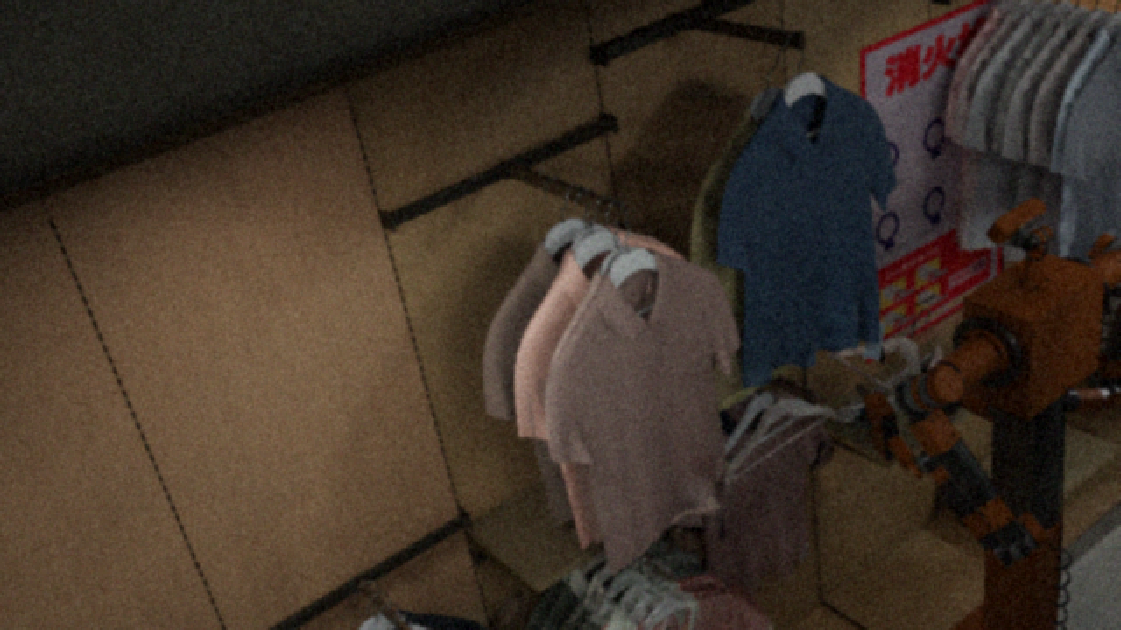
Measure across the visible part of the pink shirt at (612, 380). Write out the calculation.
Real size ≈ 51.8 cm
Edge pixels: (483, 370), (714, 389)
Size in pixels = sqrt((714 - 483)^2 + (389 - 370)^2) = 232 px
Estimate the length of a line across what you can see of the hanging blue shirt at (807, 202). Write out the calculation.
Real size ≈ 68.1 cm
Edge pixels: (796, 365), (816, 75)
Size in pixels = sqrt((816 - 796)^2 + (365 - 75)^2) = 291 px
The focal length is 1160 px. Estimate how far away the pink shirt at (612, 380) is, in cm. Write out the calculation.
Depth = focal length * real size / size in pixels = 1160 * 51.8 / 232 = 259.0 cm
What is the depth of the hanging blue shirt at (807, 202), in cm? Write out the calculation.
Depth = focal length * real size / size in pixels = 1160 * 68.1 / 291 = 271.5 cm
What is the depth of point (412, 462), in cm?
260.8
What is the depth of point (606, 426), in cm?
232.8
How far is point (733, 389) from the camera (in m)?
2.713
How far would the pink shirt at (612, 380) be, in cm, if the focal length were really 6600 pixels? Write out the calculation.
Depth = focal length * real size / size in pixels = 6600 * 51.8 / 232 = 1473.6 cm
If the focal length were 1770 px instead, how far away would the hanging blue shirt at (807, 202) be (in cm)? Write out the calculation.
Depth = focal length * real size / size in pixels = 1770 * 68.1 / 291 = 414.2 cm
